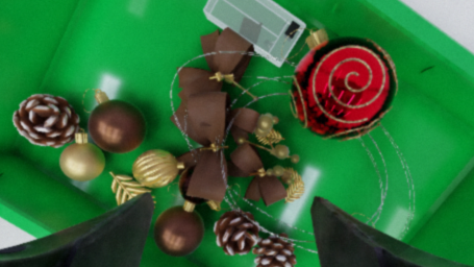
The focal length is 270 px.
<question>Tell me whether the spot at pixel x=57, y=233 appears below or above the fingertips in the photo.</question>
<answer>Below</answer>
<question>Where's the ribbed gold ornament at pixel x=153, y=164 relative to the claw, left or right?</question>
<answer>Left</answer>
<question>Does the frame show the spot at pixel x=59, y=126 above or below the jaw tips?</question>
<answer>Above</answer>
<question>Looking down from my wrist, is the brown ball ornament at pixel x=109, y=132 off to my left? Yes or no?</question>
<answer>Yes</answer>
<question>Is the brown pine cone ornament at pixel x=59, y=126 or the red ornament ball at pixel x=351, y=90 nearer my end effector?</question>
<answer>The red ornament ball</answer>
